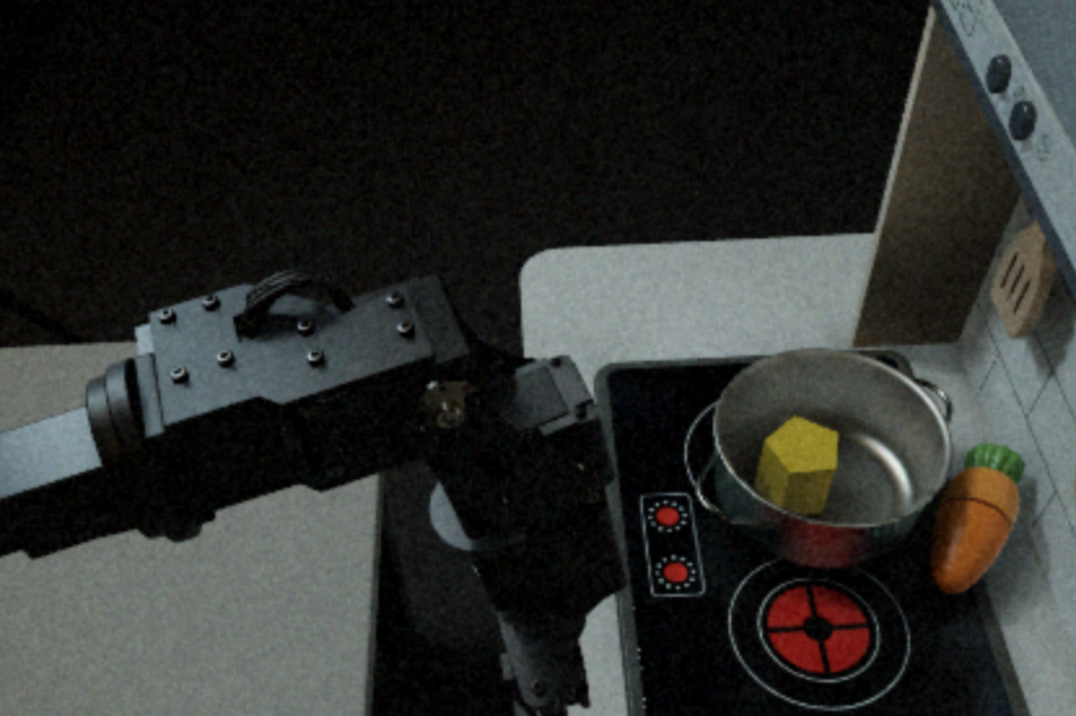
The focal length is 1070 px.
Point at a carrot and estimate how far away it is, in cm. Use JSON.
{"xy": [960, 566], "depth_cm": 53.6}
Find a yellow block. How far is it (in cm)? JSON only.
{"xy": [779, 478], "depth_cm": 56.8}
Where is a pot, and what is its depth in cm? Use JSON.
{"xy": [882, 476], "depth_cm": 60.3}
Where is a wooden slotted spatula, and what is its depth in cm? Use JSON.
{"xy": [1025, 278], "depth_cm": 53.0}
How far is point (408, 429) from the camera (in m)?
0.27
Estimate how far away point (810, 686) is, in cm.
52.9
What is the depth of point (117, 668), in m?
0.69
